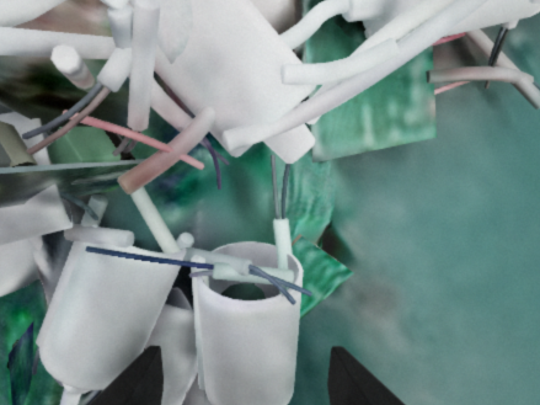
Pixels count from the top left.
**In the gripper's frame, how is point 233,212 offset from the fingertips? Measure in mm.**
Left 4 mm, then up 32 mm, then forward 28 mm

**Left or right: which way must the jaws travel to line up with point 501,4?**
Right

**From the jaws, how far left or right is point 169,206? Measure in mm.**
Left 20 mm

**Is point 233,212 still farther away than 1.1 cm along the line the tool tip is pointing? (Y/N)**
Y

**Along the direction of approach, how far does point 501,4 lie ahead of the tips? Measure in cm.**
Roughly 2.1 cm

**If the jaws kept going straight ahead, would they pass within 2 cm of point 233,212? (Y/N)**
N

